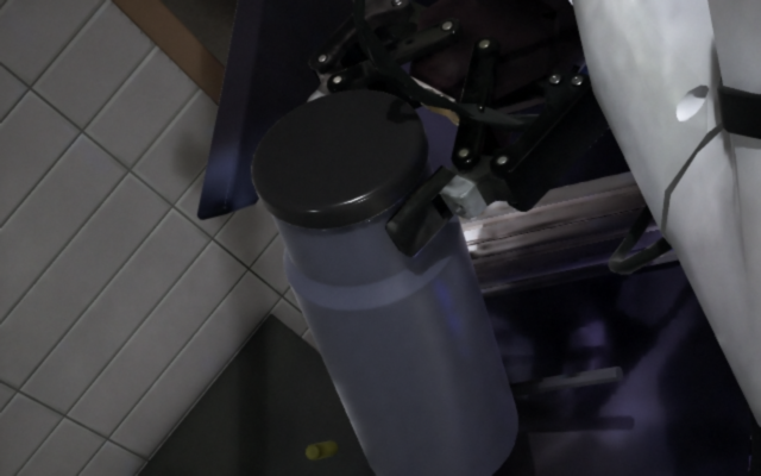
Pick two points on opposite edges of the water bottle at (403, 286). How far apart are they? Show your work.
Physical size ≈ 8.0 cm
Edge pixels: (306, 321), (472, 262)
Apparent size = √((472 − 306)² + (321 − 262)²) = 176 px
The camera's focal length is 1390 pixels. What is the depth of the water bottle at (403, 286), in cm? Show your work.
Depth = focal length × physical size / apparent size = 1390 × 8.0 / 176 = 63.2 cm
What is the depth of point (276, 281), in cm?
150.5
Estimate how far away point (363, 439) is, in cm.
70.3
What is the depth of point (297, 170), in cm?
59.3
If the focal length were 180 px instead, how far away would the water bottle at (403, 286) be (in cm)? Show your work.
Depth = focal length × physical size / apparent size = 180 × 8.0 / 176 = 8.2 cm
